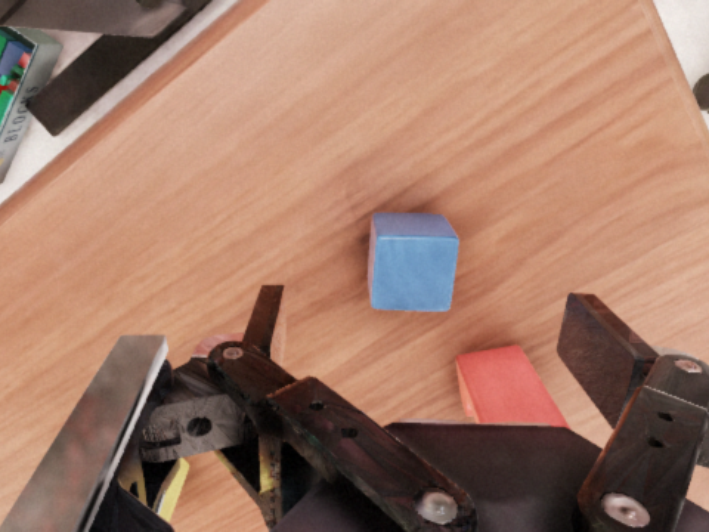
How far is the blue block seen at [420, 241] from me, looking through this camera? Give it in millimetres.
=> approximately 182 mm
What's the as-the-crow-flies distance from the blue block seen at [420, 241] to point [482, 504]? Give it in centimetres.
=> approximately 11.3 cm
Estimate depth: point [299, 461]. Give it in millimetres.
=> approximately 94 mm
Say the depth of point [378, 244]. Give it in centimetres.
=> approximately 18.2 cm
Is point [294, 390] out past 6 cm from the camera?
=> yes
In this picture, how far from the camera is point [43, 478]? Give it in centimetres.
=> approximately 7.0 cm
